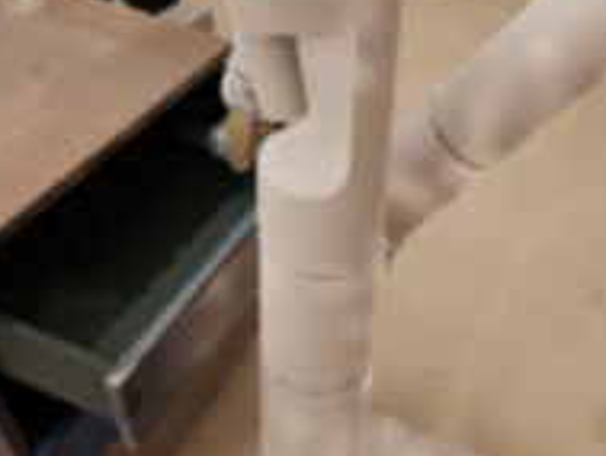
Prompt: Give me the depth of the surface at (328,78). Give it in inches. Spell it out.
Response: Twenty-two inches

Prompt: Where along the depth axis is the surface at (540,149), counting from the camera in inches? Spell it out.
Response: Ninety-one inches

Prompt: How far do you reckon the surface at (161,245) is from the surface at (101,335) in inches? Spell it out.
Response: Seven inches

